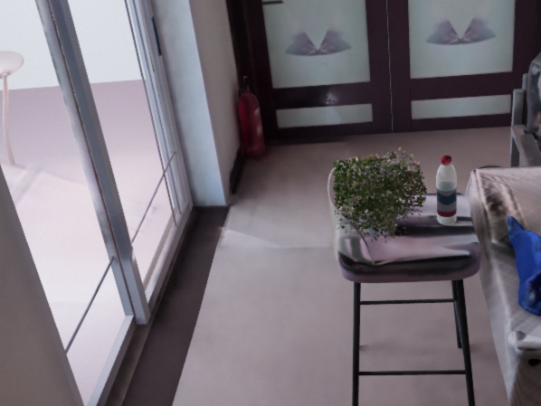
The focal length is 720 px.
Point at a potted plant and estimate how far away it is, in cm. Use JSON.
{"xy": [379, 221], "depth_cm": 224.7}
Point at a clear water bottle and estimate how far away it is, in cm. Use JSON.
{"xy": [450, 193], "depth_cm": 224.4}
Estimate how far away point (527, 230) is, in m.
2.23
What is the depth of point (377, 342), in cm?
291.1
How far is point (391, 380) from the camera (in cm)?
272.7
